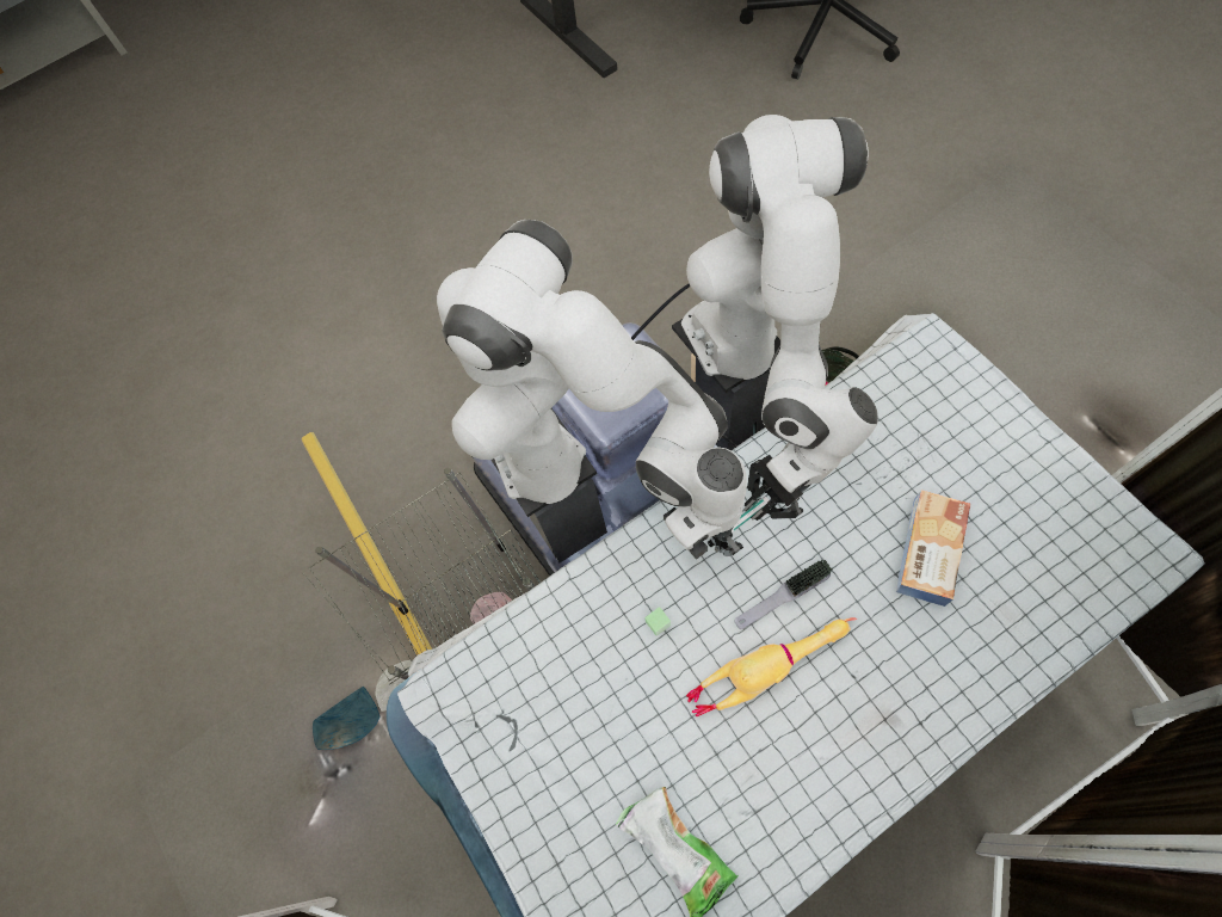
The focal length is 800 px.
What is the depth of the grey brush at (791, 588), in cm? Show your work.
True size: about 21.0 cm
Edges: (735, 624), (829, 565)
Apparent size = sqrt((829 - 735)^2 + (624 - 565)^2) = 111 px
Distance from the camera = focal length * true size / apparent size = 800 * 21.0 / 111 = 151.4 cm
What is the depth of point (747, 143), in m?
1.089
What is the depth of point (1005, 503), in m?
1.579
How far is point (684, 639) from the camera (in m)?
1.522
